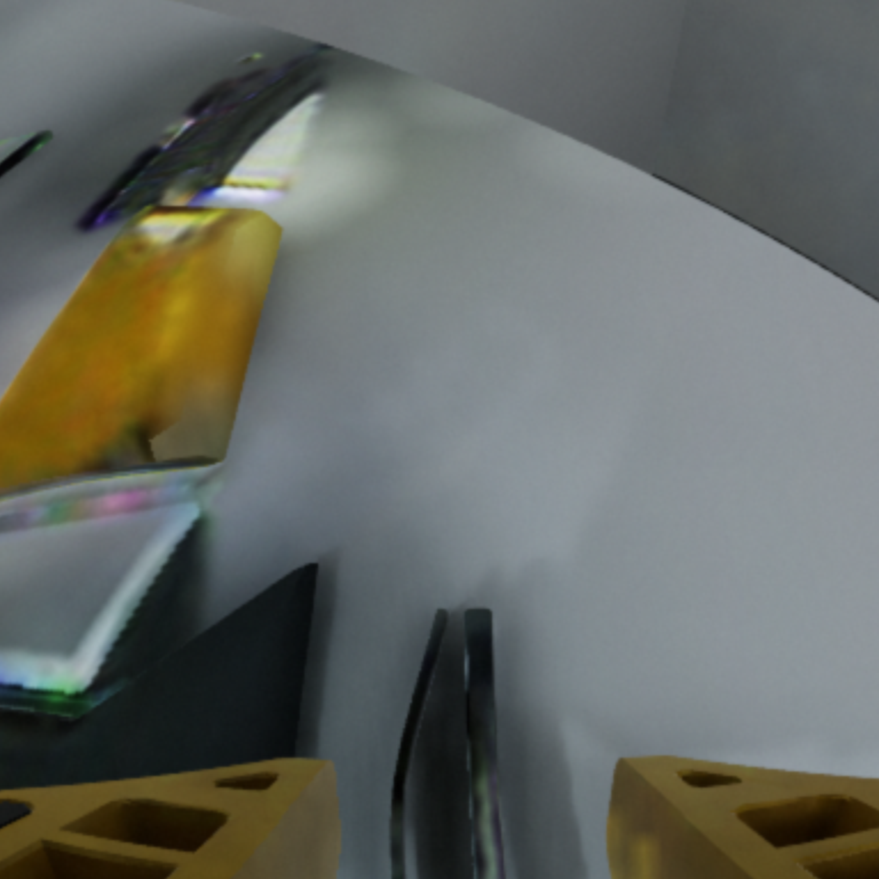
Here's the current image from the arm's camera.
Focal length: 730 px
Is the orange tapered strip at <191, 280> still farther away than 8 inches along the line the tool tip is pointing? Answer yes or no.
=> No
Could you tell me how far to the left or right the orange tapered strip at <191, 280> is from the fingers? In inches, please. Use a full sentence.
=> The left/right displacement of the orange tapered strip at <191, 280> relative to the tool tip is 2.3 inches to the left.
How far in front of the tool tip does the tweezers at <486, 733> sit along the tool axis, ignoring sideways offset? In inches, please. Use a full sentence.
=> The fingertips would draw level with the tweezers at <486, 733> after a forward move of 1.1 inches.
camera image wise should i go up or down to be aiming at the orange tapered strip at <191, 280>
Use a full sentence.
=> In the gripper's camera frame, the direction toward the orange tapered strip at <191, 280> is up.
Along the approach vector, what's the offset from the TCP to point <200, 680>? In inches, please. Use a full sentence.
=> Only counting the approach direction, point <200, 680> is forward of the fingertip plane by 1.4 inches.
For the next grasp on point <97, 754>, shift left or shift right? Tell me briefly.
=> To grasp point <97, 754>, the jaws have to slide left.
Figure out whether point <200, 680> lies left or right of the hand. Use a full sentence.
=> Relative to the end effector, point <200, 680> falls on the left.
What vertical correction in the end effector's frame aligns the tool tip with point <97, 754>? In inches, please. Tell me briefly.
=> You'd move 0.6 inches down.
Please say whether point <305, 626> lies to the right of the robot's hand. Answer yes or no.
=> No
